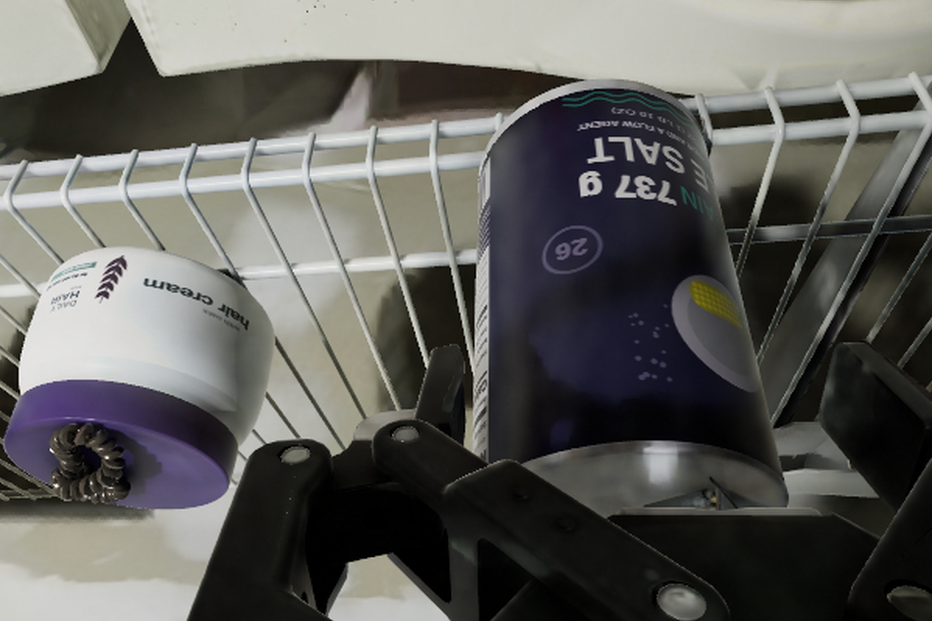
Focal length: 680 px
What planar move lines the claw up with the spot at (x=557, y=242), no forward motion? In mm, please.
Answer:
left: 18 millimetres, up: 20 millimetres
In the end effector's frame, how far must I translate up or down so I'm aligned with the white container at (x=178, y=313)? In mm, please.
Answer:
down: 31 millimetres
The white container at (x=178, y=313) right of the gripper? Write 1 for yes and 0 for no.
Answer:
0
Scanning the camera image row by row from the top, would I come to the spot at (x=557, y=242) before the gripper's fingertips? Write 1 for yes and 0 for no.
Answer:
1
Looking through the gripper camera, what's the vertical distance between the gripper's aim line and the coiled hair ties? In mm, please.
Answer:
down: 83 millimetres
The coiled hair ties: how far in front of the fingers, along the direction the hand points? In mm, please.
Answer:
61 millimetres
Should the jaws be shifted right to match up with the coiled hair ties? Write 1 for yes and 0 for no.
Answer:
0
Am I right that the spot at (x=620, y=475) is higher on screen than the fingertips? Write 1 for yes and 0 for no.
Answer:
0
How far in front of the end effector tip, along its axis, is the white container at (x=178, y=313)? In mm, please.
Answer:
100 millimetres
